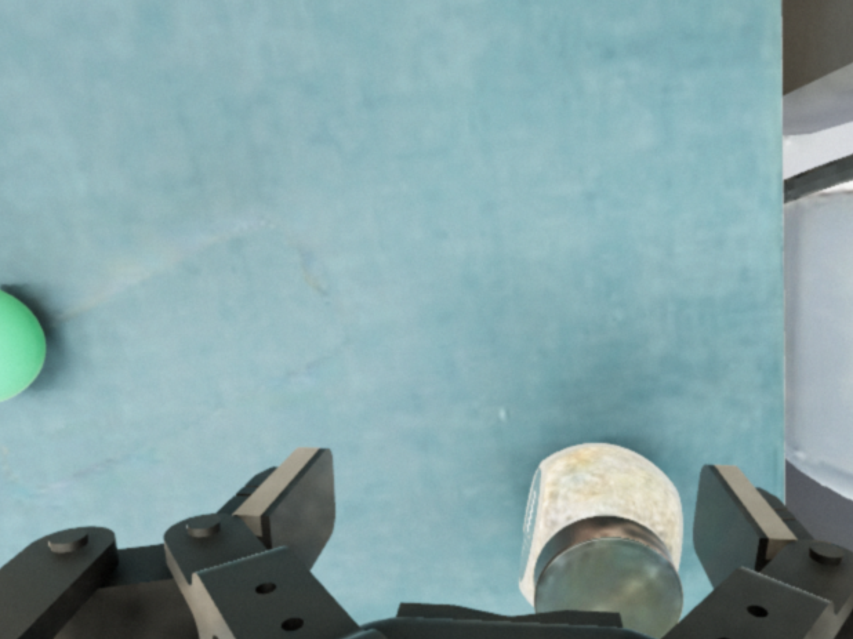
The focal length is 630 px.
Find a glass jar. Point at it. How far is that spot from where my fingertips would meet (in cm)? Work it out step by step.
Where the fingertips would meet: at (515, 484), depth ≈ 15.5 cm
Glass jar: at (641, 490), depth ≈ 29.7 cm
Forward = object depth - fingertip depth = 29.7 - 15.5 = 14.2 cm
Right of the fingertips ≈ 6.1 cm
Down from the fingertips ≈ 2.1 cm
Distance = √(forward² + right² + down²) = √(14.2² + 6.1² + 2.1²) = 15.6 cm
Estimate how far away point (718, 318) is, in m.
0.341
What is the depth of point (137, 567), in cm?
10.1
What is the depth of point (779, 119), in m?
0.312
